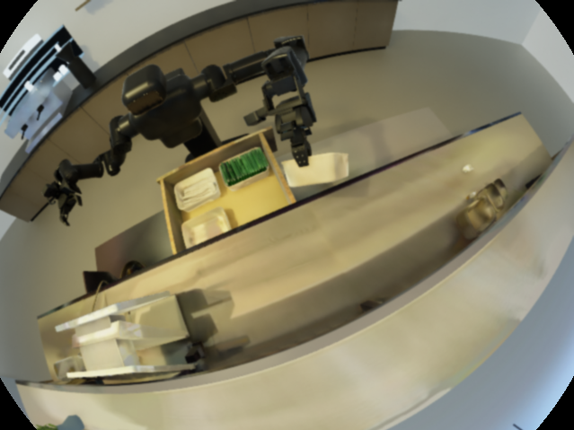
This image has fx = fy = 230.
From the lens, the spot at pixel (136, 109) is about 56.6cm away.
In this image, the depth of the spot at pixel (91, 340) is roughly 37.7cm.
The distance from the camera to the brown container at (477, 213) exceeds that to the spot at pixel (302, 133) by 14.8cm.
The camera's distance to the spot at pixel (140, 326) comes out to 47.4cm.
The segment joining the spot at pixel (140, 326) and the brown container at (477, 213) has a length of 121.4cm.
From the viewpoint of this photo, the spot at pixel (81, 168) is 73.0cm away.
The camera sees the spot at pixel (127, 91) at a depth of 51.1cm.
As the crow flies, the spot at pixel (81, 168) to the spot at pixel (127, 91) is 53.2cm.
